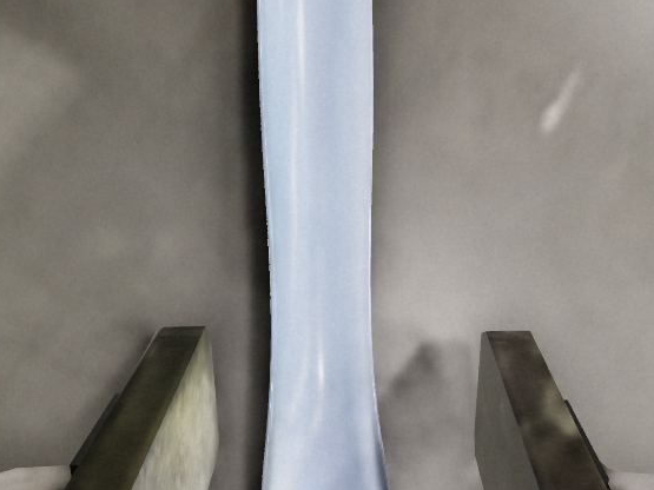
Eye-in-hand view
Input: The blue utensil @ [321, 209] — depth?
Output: 99 mm.
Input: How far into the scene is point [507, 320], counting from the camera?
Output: 106 mm.
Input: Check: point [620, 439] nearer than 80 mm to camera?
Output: Nope.
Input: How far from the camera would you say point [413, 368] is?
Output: 108 mm.
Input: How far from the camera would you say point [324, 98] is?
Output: 98 mm.
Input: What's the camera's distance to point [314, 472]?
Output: 104 mm.
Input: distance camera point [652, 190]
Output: 103 mm.
